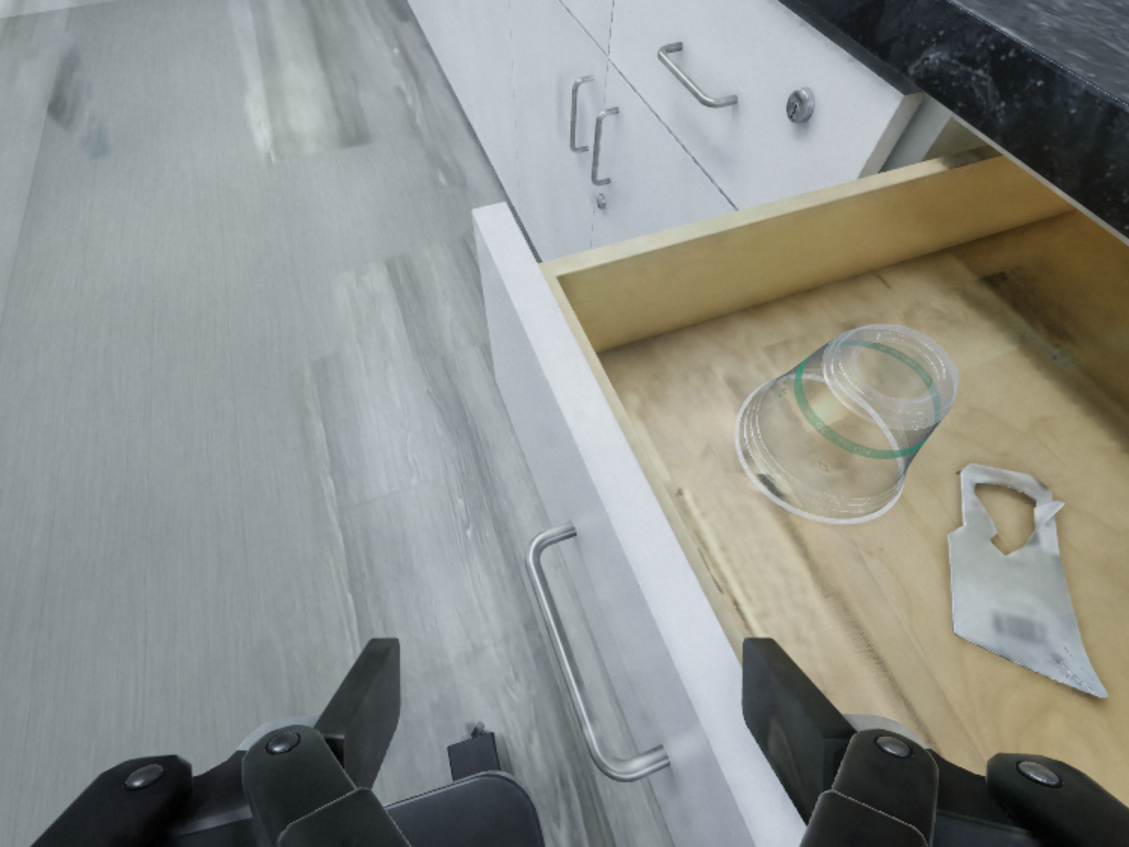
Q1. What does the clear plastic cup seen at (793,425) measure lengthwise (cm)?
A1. Roughly 10.9 cm at its longest.

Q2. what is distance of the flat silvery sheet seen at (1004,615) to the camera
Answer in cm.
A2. Maybe 25.8 cm.

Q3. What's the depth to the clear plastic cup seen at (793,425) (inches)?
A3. Estimated at 10.8 in.

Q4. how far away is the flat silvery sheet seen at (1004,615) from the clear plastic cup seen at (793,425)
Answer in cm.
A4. Straight line: 13.6 cm.

